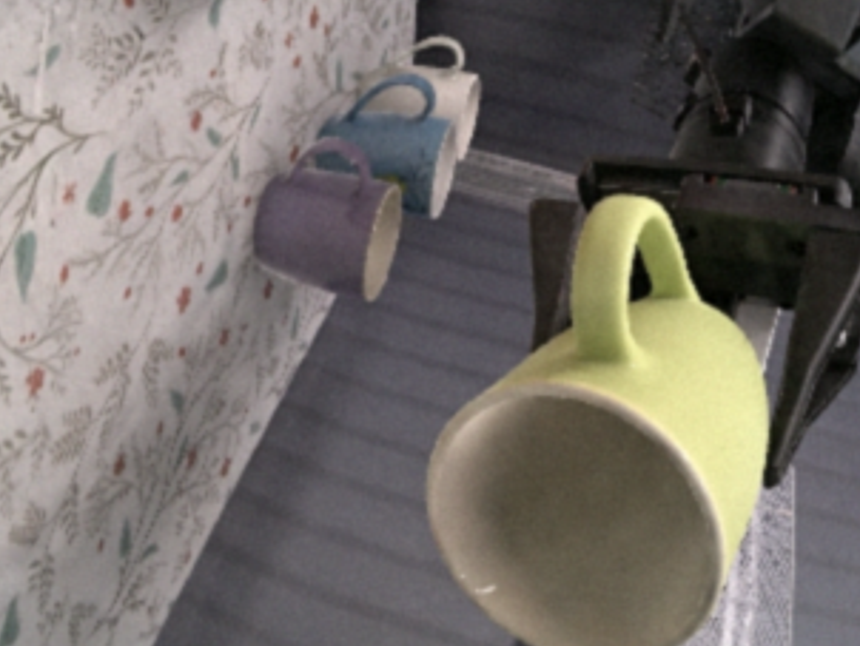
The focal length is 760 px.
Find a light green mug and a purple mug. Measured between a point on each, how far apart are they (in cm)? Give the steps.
Light green mug: pixel (596, 436), depth ≈ 25.7 cm
Purple mug: pixel (320, 234), depth ≈ 50.7 cm
Gap across the image ≈ 15.7 cm
Depth gap = 50.7 − 25.7 = 25.0 cm
Total distance = √(gap across the image² + depth gap²) = √(15.7² + 25.0²) = 29.5 cm
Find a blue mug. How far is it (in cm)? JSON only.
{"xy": [394, 157], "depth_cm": 57.3}
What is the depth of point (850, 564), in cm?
62.1
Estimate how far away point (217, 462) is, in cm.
59.2
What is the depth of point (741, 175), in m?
0.23
